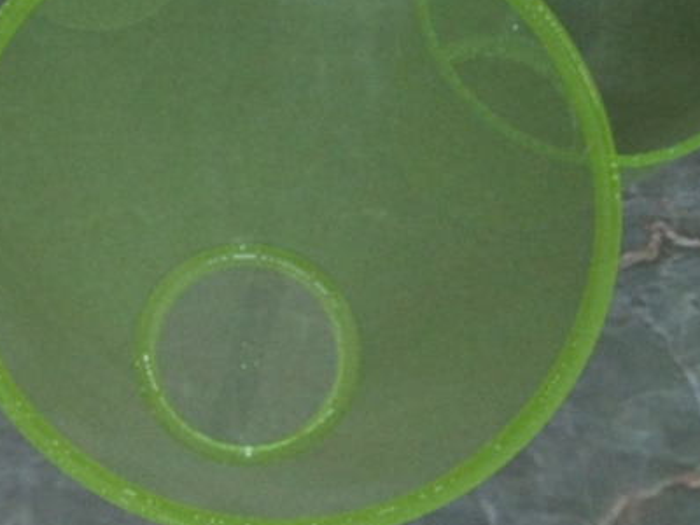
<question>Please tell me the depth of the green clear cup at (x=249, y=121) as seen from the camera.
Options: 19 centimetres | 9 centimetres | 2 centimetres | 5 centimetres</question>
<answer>19 centimetres</answer>
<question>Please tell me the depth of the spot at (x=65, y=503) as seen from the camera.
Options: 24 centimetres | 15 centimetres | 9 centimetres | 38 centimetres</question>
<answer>24 centimetres</answer>
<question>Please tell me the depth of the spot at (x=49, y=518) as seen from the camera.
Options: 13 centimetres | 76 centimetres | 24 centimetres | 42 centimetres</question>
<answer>24 centimetres</answer>
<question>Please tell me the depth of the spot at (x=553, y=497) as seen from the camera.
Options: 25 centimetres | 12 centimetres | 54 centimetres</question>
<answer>25 centimetres</answer>
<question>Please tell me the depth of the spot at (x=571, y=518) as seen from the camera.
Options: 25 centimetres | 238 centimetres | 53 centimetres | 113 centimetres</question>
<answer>25 centimetres</answer>
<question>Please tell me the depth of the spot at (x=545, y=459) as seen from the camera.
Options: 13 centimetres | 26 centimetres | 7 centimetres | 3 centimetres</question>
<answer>26 centimetres</answer>
